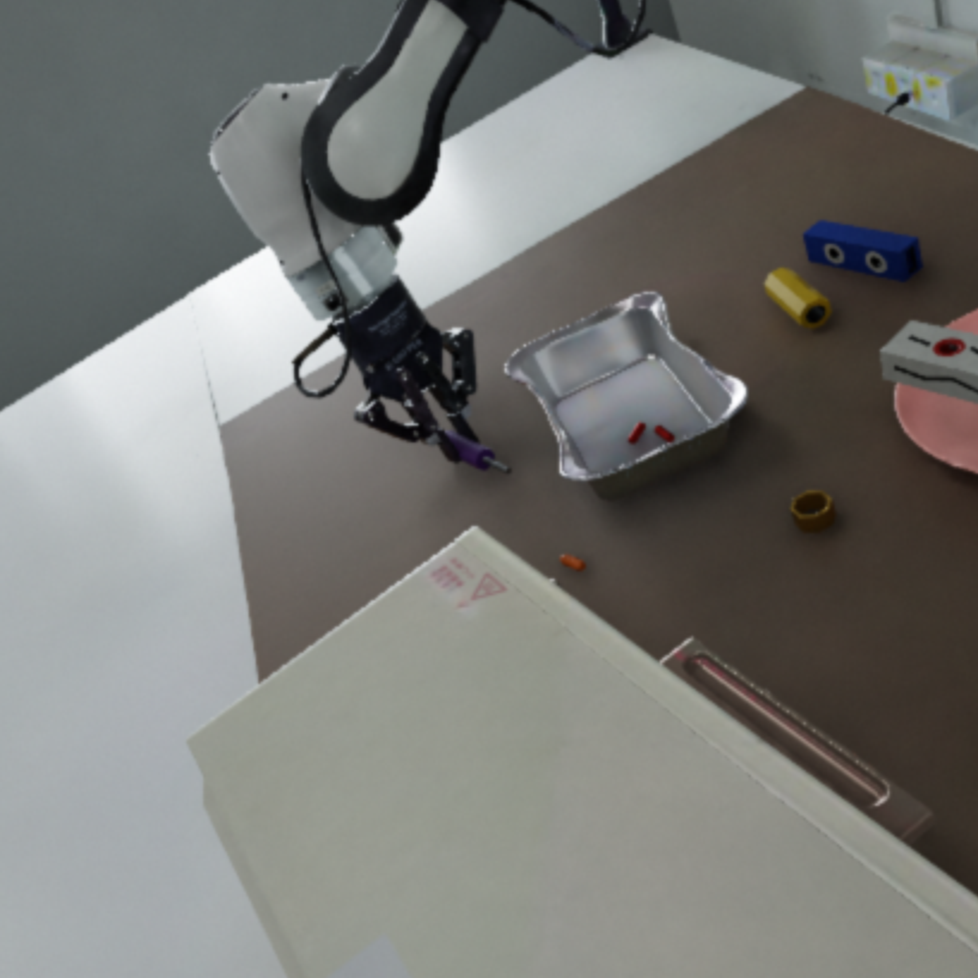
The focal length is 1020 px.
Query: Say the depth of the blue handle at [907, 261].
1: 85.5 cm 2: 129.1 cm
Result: 1
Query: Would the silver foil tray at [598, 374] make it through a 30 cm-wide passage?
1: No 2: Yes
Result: 2
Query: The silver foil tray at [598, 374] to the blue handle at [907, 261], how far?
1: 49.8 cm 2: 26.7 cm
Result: 2
